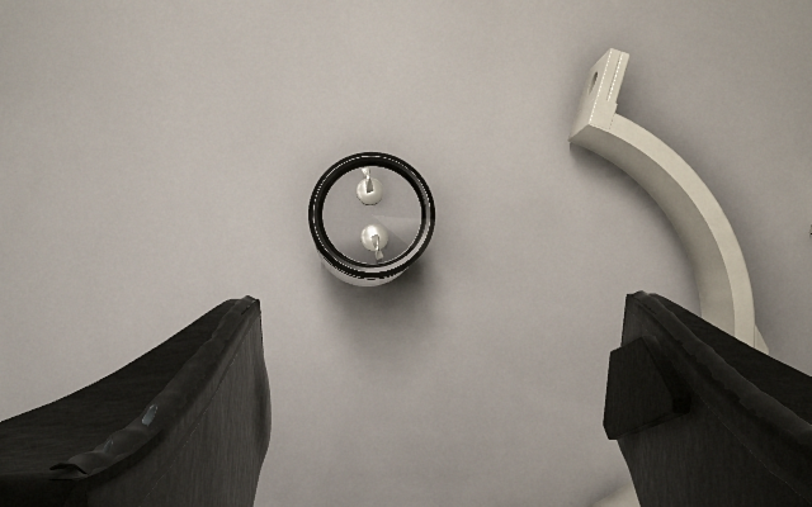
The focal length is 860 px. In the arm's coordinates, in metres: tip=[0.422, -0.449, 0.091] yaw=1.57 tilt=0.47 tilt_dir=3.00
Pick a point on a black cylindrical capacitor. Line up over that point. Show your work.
Black cylindrical capacitor: pixel (372, 221)
Going straight down, the gripper lands at: (398, 338)
Error right in the picture ≈ -0.008 m
Error up in the picture ≈ 0.027 m
Picture right, in the arm's axes = (cos(yaw), sin(yaw)) = (cos(1.57), sin(1.57)) = (0.001, 1.000)
Picture up, in the arm's axes = (-sin(yaw), cos(yaw)) = (-1.000, 0.001)
Move = error right × picture right + error up × picture up = -0.008 × (0.001, 1.000) + 0.027 × (-1.000, 0.001) = (-0.027, -0.008) m
New position = tip + move = (0.422, -0.449) + (-0.027, -0.008) = (0.395, -0.457) m
Length of the move = √((-0.027)² + (-0.008)²) = 0.028 m
Lined up before moving (within 0.02 m)? 0.028 ≥ 0.02, so no
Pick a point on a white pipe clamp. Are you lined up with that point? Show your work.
White pipe clamp: pixel (736, 311)
Going straight down, the gripper lands at: (398, 338)
Error right in the picture ≈ 0.084 m
Error up in the picture ≈ 0.007 m
Picture right, in the arm's axes = (cos(yaw), sin(yaw)) = (cos(1.57), sin(1.57)) = (0.001, 1.000)
Picture up, in the arm's axes = (-sin(yaw), cos(yaw)) = (-1.000, 0.001)
Move = error right × picture right + error up × picture up = 0.084 × (0.001, 1.000) + 0.007 × (-1.000, 0.001) = (-0.007, 0.084) m
New position = tip + move = (0.422, -0.449) + (-0.007, 0.084) = (0.415, -0.365) m
Length of the move = √((-0.007)² + 0.084²) = 0.084 m
Lined up (within 0.02 m)? 0.084 ≥ 0.02, so no
